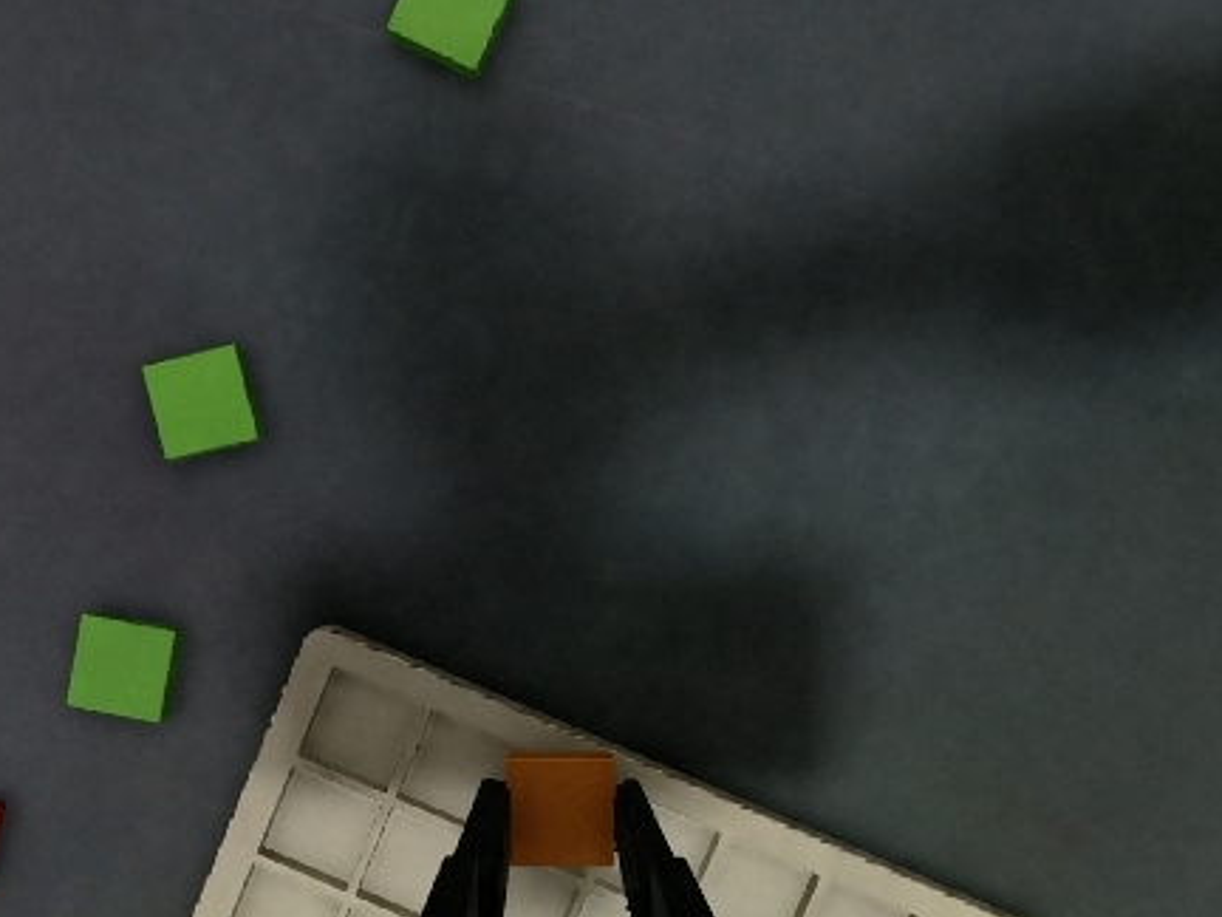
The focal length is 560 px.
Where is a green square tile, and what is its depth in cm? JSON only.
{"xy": [188, 420], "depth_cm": 15.5}
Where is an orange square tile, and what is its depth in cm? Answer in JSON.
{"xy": [550, 808], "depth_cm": 13.5}
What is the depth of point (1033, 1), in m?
0.155
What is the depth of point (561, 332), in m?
0.158
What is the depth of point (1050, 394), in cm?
15.8
